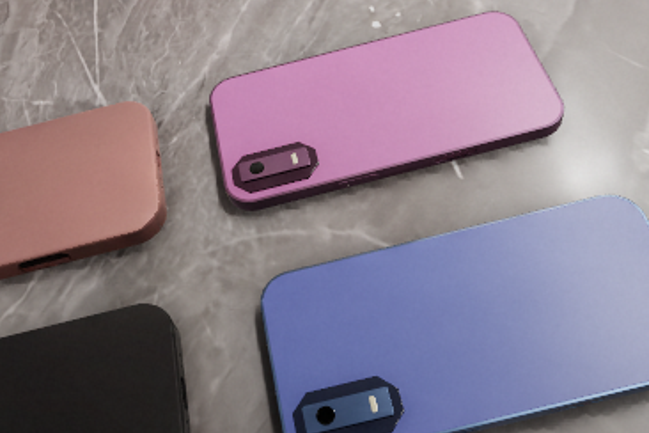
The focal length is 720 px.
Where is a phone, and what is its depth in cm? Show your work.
Position in the image: (460, 78)
Opposite edges: (218, 150), (543, 67)
Size in the image = sqrt((543 - 218)**2 + (150 - 67)**2) = 335 px
Actual size ~ 14.7 cm
Depth = focal length * actual size / size in the image = 720 * 14.7 / 335 = 31.6 cm
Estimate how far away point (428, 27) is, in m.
0.339
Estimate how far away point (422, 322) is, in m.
0.258
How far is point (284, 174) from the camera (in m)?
0.302
